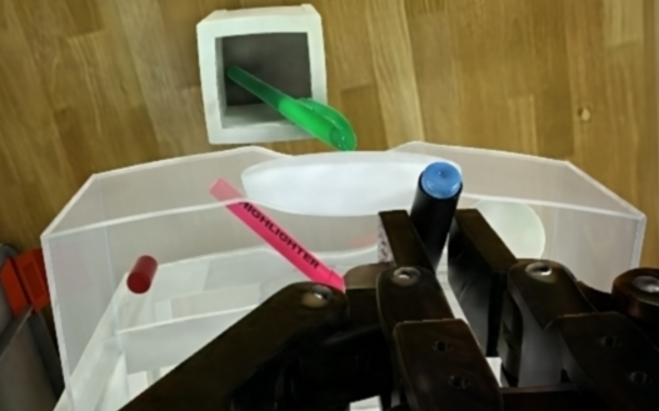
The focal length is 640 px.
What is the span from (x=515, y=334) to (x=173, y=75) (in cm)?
35.8

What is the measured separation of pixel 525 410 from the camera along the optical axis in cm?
9.3

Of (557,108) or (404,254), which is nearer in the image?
(404,254)

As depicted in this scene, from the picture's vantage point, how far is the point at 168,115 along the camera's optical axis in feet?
1.46

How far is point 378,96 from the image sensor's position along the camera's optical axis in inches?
17.75

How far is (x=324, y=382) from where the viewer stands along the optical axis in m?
0.12

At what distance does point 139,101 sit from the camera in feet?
1.44

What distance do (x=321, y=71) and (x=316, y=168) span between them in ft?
0.39

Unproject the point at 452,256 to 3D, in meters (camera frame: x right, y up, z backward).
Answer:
(0.030, -0.013, -0.160)

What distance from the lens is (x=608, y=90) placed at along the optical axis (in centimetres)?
46.2

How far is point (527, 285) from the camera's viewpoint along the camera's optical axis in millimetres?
122

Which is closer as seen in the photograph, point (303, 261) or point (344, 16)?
point (303, 261)

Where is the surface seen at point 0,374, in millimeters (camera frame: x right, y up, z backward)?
(-218, -112, -420)

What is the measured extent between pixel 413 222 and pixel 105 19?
0.34 metres

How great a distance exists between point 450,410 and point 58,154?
1.390ft

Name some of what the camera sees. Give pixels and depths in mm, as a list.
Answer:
- green marker [244, 78]: 403 mm
- dark red peg [145, 275]: 310 mm
- black marker [434, 183]: 144 mm

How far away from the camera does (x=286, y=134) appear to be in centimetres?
35.8

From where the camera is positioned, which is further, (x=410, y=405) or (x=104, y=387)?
(x=104, y=387)
